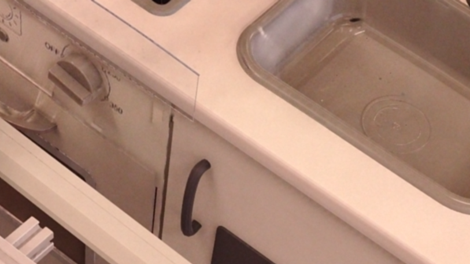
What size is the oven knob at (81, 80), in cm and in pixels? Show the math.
Real span: about 4.0 cm
Edge pixels: (60, 60), (97, 96)
Apparent span = sqrt((97 - 60)^2 + (96 - 60)^2) = 52 px
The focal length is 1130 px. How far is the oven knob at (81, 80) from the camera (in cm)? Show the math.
Distance from the camera = focal length * real span / apparent span = 1130 * 4.0 / 52 = 86.9 cm
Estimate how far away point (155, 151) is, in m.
0.91
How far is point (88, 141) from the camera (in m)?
0.96
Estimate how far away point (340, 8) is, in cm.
96.8
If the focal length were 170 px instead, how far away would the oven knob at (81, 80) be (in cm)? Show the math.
Distance from the camera = focal length * real span / apparent span = 170 * 4.0 / 52 = 13.1 cm
